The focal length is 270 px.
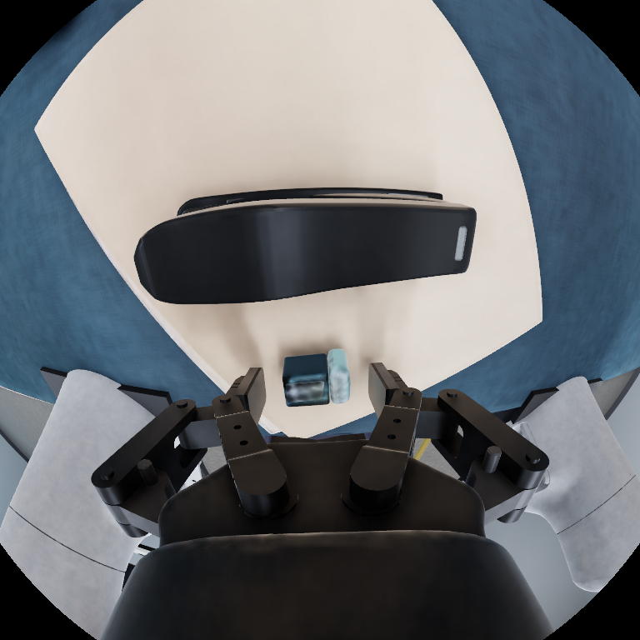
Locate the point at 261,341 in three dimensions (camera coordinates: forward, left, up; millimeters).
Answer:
(149, 33, -12)

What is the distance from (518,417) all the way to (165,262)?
31.9cm

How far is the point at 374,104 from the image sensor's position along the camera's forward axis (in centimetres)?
8.7

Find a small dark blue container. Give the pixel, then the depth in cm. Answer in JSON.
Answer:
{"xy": [302, 377], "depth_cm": 13.7}

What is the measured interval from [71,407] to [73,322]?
0.226ft

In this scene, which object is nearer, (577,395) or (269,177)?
(269,177)

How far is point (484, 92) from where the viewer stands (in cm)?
7.9

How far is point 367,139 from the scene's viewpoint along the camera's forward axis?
3.78 inches

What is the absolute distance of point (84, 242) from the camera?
0.380 ft

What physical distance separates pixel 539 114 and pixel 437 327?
0.492 feet

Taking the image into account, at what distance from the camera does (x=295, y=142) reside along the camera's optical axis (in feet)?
0.32

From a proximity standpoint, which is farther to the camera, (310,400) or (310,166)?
(310,400)

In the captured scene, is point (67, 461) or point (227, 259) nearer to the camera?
point (227, 259)

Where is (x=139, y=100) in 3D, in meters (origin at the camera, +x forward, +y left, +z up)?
(0.076, 0.085, 0.103)

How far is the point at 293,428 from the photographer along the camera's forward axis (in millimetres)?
193

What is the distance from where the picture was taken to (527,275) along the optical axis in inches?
5.17

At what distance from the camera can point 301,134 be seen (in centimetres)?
9.4

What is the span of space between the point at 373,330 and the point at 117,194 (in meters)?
0.16
